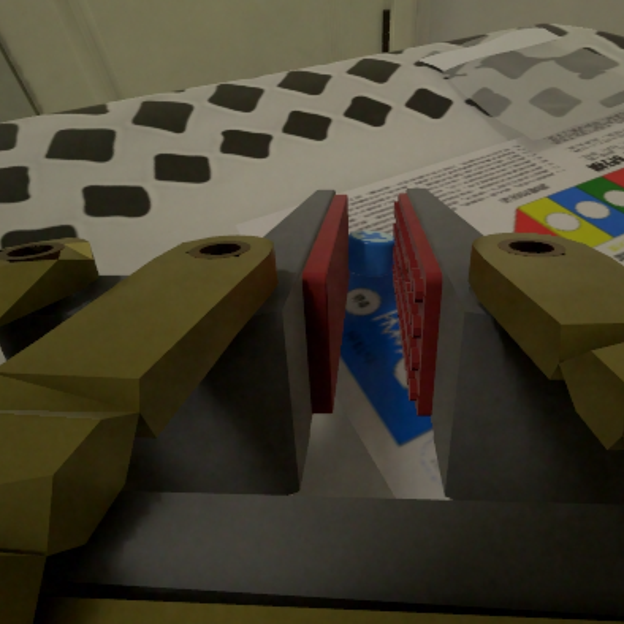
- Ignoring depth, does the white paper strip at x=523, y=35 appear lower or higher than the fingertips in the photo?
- The white paper strip at x=523, y=35 is higher in the photo.
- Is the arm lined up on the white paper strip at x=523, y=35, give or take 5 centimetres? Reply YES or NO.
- NO
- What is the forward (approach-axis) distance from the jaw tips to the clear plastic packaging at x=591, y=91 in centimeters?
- 13.1 centimetres ahead.
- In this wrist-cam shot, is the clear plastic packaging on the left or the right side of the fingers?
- Right, judging by the image.
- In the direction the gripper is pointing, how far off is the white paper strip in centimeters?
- The white paper strip: 19.5 centimetres.
